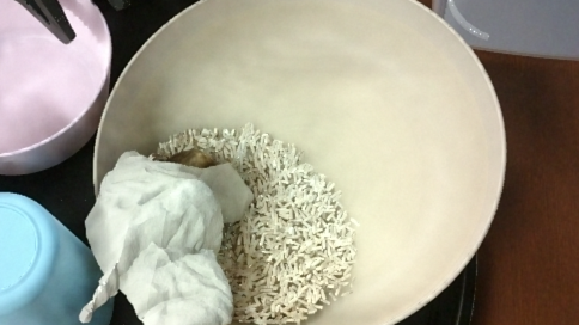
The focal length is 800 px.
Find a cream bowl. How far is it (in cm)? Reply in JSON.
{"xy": [278, 57], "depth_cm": 46.0}
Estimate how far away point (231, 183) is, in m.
0.411
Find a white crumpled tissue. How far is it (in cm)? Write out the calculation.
Pixel: (168, 218)
Endpoints: (91, 245), (221, 268)
Apparent span = √((221 − 91)² + (268 − 245)²) = 132 px
True span ≈ 6.2 cm
Distance = focal length × true span ÷ apparent span = 800 × 6.2 ÷ 132 = 37.6 cm
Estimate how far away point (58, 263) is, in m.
0.346
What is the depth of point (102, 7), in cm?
49.9
